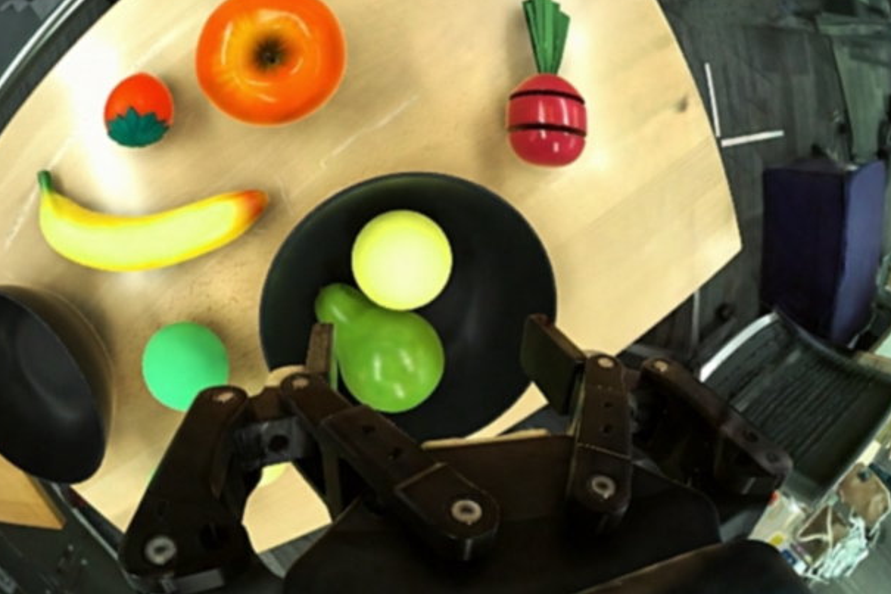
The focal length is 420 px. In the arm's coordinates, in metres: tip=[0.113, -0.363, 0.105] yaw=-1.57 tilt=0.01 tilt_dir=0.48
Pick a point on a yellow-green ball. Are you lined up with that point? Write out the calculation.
Yellow-green ball: pixel (391, 257)
Spot straight below the gripper: (404, 283)
Gap right in the image ≈ -0.007 m
Gap up in the image ≈ 0.014 m
Image right, in the arm's axes = (cos(yaw), sin(yaw)) = (cos(-1.57), sin(-1.57)) = (0.001, -1.000)
Image up, in the arm's axes = (-sin(yaw), cos(yaw)) = (1.000, 0.001)
Move = gap right × image right + gap up × image up = -0.007 × (0.001, -1.000) + 0.014 × (1.000, 0.001) = (0.014, 0.007) m
Target = tip + move = (0.113, -0.363) + (0.014, 0.007) = (0.127, -0.356) m
Distance to move = √(0.014² + 0.007²) = 0.016 m
Lined up (within 0.02 m)? 0.016 < 0.02, so yes
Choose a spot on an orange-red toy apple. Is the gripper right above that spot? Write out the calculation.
Orange-red toy apple: pixel (256, 84)
Spot straight below the gripper: (404, 283)
Gap right in the image ≈ -0.070 m
Gap up in the image ≈ 0.101 m
Image right, in the arm's axes = (cos(yaw), sin(yaw)) = (cos(-1.57), sin(-1.57)) = (0.001, -1.000)
Image up, in the arm's axes = (-sin(yaw), cos(yaw)) = (1.000, 0.001)
Move = gap right × image right + gap up × image up = -0.070 × (0.001, -1.000) + 0.101 × (1.000, 0.001) = (0.101, 0.070) m
Target = tip + move = (0.113, -0.363) + (0.101, 0.070) = (0.214, -0.293) m
Distance to move = √(0.101² + 0.070²) = 0.123 m
Lined up (within 0.02 m)? 0.123 ≥ 0.02, so no
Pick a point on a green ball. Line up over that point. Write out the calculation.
Green ball: pixel (189, 358)
Spot straight below the gripper: (404, 283)
Gap right in the image ≈ -0.130 m
Gap up in the image ≈ -0.048 m
Image right, in the arm's axes = (cos(yaw), sin(yaw)) = (cos(-1.57), sin(-1.57)) = (0.001, -1.000)
Image up, in the arm's axes = (-sin(yaw), cos(yaw)) = (1.000, 0.001)
Move = gap right × image right + gap up × image up = -0.130 × (0.001, -1.000) + (-0.048) × (1.000, 0.001) = (-0.048, 0.130) m
Target = tip + move = (0.113, -0.363) + (-0.048, 0.130) = (0.065, -0.233) m
Distance to move = √((-0.048)² + 0.130²) = 0.139 m
Lined up to begin with (within 0.02 m)? 0.139 ≥ 0.02, so no
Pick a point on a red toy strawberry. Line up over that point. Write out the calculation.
Red toy strawberry: pixel (134, 111)
Spot straight below the gripper: (404, 283)
Gap right in the image ≈ -0.151 m
Gap up in the image ≈ 0.101 m
Image right, in the arm's axes = (cos(yaw), sin(yaw)) = (cos(-1.57), sin(-1.57)) = (0.001, -1.000)
Image up, in the arm's axes = (-sin(yaw), cos(yaw)) = (1.000, 0.001)
Move = gap right × image right + gap up × image up = -0.151 × (0.001, -1.000) + 0.101 × (1.000, 0.001) = (0.101, 0.151) m
Target = tip + move = (0.113, -0.363) + (0.101, 0.151) = (0.214, -0.212) m
Distance to move = √(0.101² + 0.151²) = 0.182 m
Lined up to begin with (within 0.02 m)? 0.182 ≥ 0.02, so no
